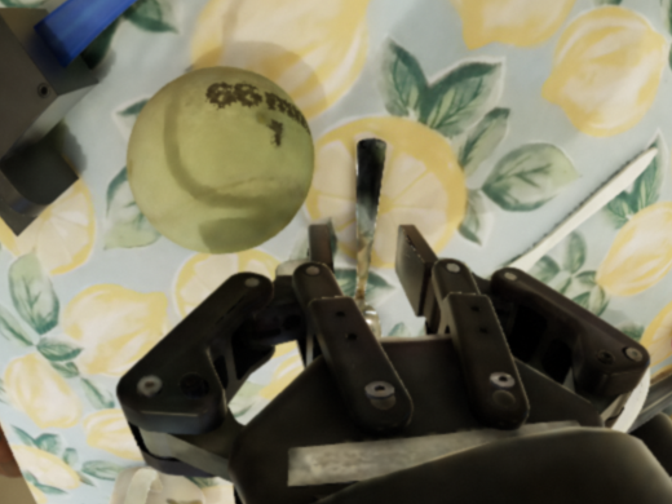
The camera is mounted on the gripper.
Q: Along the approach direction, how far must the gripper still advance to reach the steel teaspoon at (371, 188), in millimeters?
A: 21 millimeters
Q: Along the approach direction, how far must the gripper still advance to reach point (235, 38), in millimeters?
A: 23 millimeters
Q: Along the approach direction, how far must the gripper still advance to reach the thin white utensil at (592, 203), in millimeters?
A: 19 millimeters
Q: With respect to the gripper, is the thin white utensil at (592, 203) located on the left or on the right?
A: Right
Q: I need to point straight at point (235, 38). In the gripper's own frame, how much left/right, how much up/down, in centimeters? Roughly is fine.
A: Left by 5 centimeters; up by 8 centimeters
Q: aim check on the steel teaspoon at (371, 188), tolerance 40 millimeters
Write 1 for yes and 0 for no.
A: 1
